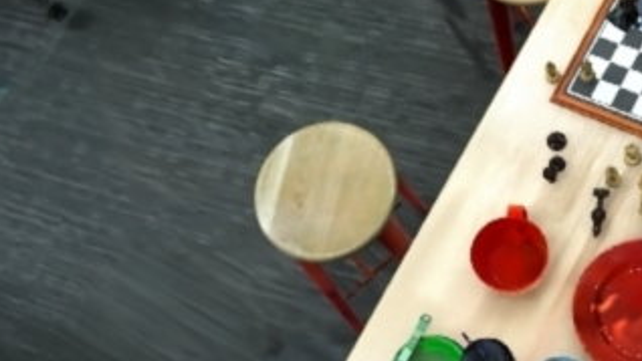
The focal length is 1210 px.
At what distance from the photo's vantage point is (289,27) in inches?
145.11

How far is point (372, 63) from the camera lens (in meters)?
3.561

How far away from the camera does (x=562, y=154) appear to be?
2252 mm

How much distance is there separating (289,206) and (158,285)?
922 millimetres

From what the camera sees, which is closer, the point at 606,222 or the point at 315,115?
the point at 606,222

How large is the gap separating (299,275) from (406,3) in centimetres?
87.8

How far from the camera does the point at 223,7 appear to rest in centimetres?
377.9

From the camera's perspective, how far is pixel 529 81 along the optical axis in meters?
2.320

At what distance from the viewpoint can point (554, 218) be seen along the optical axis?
2.214 m

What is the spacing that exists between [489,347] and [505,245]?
31.8cm

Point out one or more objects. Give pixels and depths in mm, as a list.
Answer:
- red plate (628, 309): 2115 mm
- red cup (509, 271): 2203 mm

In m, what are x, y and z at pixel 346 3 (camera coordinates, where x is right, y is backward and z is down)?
(0.076, -3.658, -0.537)

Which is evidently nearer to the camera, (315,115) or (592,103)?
(592,103)

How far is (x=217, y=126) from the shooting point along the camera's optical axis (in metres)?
3.640

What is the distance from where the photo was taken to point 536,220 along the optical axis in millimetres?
2222

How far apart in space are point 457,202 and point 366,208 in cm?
42.0

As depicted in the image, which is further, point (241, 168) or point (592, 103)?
point (241, 168)

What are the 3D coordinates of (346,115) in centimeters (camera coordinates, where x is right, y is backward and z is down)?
(7.3, -352.7, -18.8)
